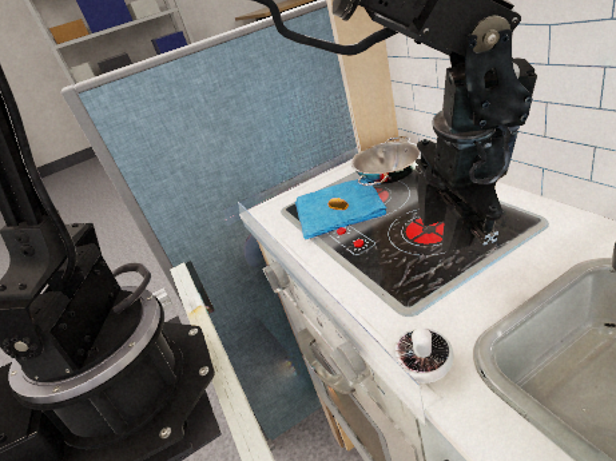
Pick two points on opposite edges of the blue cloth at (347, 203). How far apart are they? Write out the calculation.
Actual span ≈ 11.0 cm
Edges: (299, 218), (377, 194)
Span in pixels = √((377 − 299)² + (218 − 194)²) = 82 px
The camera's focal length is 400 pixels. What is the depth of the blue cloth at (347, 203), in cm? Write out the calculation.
Depth = focal length × actual span ÷ span in pixels = 400 × 11.0 ÷ 82 = 53.7 cm
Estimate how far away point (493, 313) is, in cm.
33.9
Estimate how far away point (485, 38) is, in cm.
21.0
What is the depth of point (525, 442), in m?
0.251
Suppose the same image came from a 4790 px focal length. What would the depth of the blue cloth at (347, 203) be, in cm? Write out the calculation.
Depth = focal length × actual span ÷ span in pixels = 4790 × 11.0 ÷ 82 = 642.6 cm
